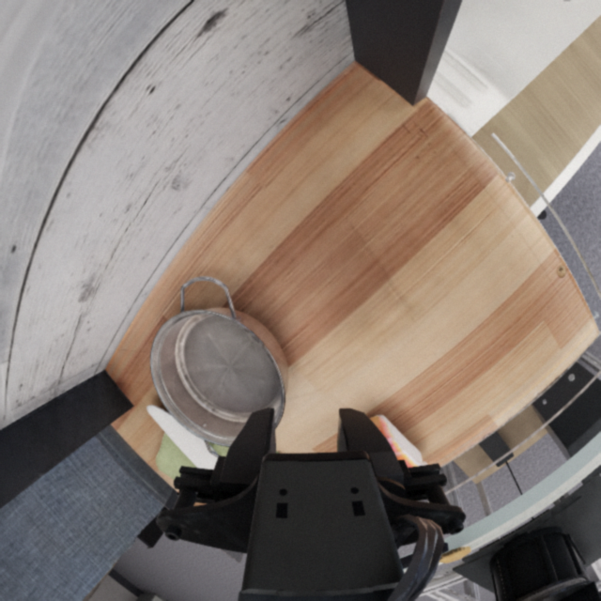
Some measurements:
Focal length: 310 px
distance between point <91, 549> and the silver metal pot located at <193, 381> = 0.205 meters.
camera range to the silver metal pot located at <193, 381> = 0.222 meters.
estimated depth of point <343, 401> = 0.199 meters.
